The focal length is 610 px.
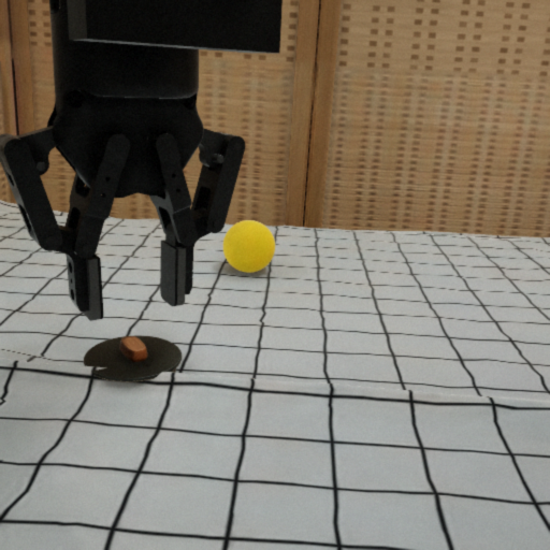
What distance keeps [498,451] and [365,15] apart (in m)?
0.806

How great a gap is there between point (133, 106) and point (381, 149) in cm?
75.4

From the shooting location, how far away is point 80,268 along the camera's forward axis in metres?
0.336

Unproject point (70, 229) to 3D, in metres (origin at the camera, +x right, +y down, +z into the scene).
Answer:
(-0.112, -0.025, 0.335)

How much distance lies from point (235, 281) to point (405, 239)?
0.265 m

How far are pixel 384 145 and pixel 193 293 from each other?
601mm

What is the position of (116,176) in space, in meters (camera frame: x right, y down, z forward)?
(-0.083, -0.052, 0.322)

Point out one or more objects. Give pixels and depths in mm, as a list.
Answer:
- yellow ball (246, 244): 566 mm

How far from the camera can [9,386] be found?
1.178 feet

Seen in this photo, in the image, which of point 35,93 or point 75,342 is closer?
point 75,342

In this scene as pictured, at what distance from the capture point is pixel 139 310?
0.484 metres

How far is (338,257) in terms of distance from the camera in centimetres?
65.0

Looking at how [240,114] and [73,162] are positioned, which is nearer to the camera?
[73,162]

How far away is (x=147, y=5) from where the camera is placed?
24.7 cm

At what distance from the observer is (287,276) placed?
582 mm

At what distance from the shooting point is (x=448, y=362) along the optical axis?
1.394 feet

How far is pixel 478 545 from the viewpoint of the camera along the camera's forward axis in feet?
0.856

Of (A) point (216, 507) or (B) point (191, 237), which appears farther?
(B) point (191, 237)
